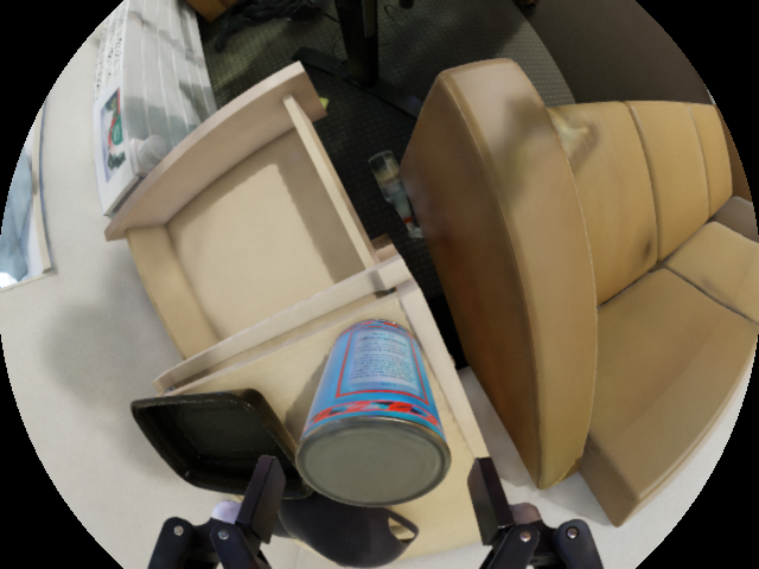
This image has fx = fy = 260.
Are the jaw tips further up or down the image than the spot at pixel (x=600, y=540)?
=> Up.
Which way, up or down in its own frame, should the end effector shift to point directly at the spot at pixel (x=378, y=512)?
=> down
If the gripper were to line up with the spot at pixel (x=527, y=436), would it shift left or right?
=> right
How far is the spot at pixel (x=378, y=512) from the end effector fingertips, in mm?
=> 224
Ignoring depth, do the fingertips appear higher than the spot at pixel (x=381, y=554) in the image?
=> Yes.
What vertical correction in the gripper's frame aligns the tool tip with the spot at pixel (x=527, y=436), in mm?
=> 244 down
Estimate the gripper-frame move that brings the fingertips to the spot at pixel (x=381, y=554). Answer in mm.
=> 4 to the right / 234 down / 13 forward
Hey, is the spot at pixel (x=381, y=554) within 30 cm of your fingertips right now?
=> Yes.
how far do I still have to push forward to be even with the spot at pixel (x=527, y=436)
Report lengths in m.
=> 0.187
